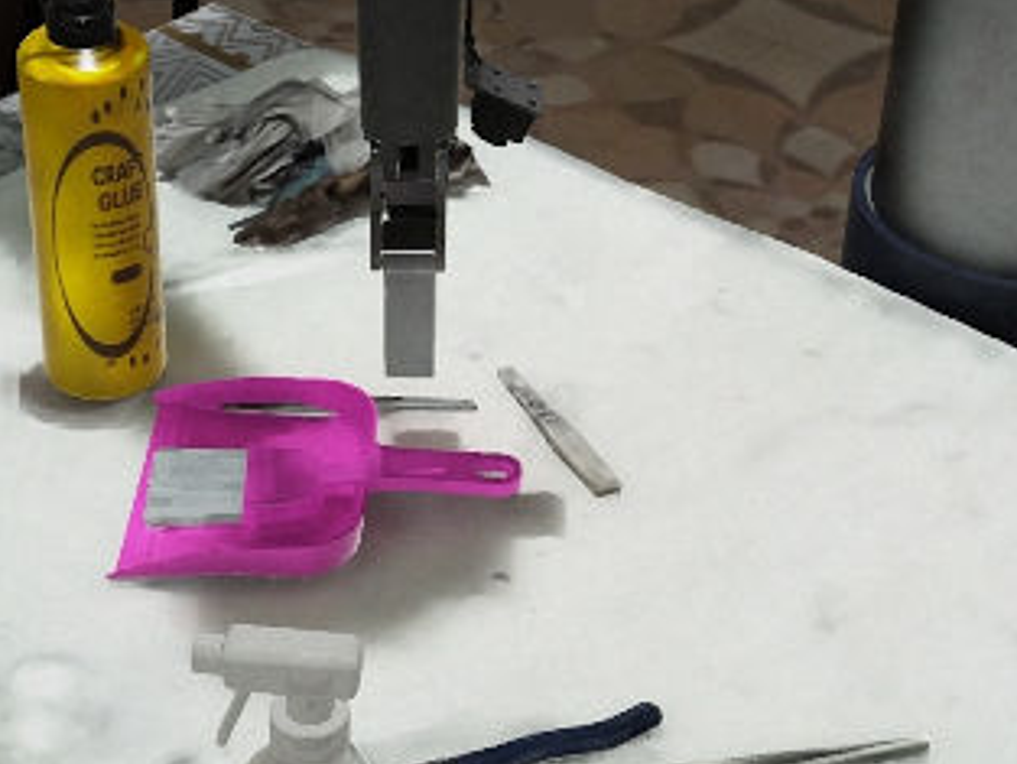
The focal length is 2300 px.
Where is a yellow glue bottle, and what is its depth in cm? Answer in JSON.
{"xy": [89, 229], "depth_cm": 106.6}
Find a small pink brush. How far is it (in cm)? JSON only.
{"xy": [284, 482], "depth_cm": 104.4}
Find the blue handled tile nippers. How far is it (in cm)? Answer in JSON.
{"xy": [514, 762], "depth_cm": 91.0}
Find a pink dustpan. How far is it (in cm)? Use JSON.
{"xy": [303, 544], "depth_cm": 103.0}
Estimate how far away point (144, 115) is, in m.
1.051
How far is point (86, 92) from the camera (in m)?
1.025
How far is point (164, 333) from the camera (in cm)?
113.3
